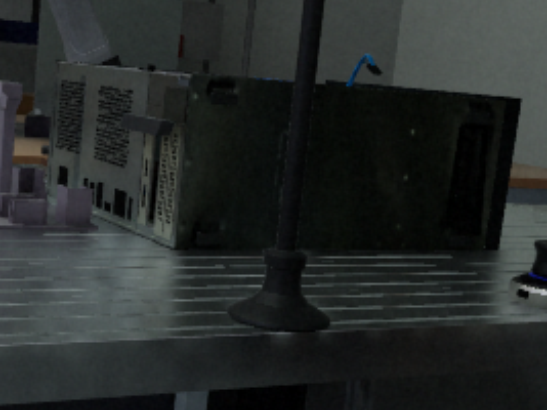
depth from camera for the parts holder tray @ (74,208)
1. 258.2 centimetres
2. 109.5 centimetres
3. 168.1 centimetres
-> 2.
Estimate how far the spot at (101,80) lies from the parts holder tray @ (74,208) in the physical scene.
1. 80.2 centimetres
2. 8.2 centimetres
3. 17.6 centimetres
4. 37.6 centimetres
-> 3.
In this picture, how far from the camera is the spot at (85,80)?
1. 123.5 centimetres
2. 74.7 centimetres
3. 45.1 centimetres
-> 1.
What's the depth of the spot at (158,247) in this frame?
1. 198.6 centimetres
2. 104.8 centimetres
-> 2.
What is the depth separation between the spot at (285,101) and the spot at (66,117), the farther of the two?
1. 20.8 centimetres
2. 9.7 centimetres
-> 1.
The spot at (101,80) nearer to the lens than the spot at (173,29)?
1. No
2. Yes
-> 2.
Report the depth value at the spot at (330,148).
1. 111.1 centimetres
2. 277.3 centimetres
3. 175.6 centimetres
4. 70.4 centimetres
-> 1.
